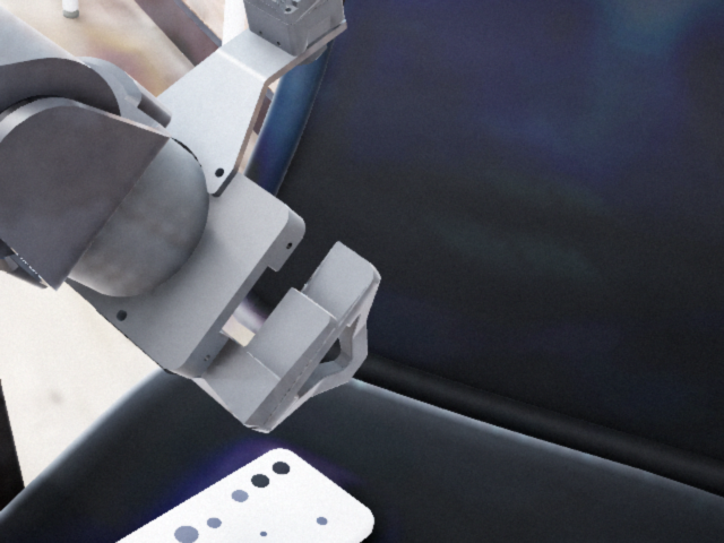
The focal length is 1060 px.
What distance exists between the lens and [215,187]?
0.349 m

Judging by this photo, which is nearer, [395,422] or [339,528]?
[339,528]

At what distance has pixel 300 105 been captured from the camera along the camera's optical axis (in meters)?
0.691

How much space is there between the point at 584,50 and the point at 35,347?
868 millimetres

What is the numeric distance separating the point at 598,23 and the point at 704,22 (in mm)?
64

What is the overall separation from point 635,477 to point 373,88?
305mm

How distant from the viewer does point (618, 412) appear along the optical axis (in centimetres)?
71.1

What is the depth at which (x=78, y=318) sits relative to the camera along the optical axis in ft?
4.475

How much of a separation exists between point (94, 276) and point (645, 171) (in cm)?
42.4

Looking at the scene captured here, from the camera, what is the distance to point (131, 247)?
1.068 feet

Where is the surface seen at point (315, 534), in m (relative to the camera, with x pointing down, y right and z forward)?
(0.144, -0.026, 0.582)

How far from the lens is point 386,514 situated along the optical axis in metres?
0.623

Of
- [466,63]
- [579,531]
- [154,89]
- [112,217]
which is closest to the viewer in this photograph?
[112,217]

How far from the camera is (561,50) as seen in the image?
2.222ft

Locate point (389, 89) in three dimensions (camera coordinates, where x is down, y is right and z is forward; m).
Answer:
(-0.118, 0.018, 0.691)

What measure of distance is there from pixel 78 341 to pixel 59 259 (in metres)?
1.077

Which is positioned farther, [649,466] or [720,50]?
[649,466]

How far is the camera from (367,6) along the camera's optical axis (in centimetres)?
69.3

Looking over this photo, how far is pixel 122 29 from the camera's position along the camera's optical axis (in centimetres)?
203.2

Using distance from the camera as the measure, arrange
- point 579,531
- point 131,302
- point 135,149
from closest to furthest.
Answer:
point 135,149 < point 131,302 < point 579,531

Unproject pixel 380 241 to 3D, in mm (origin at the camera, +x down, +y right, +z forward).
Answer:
(-20, 13, 719)

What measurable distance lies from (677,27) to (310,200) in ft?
0.853

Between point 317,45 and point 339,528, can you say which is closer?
point 317,45
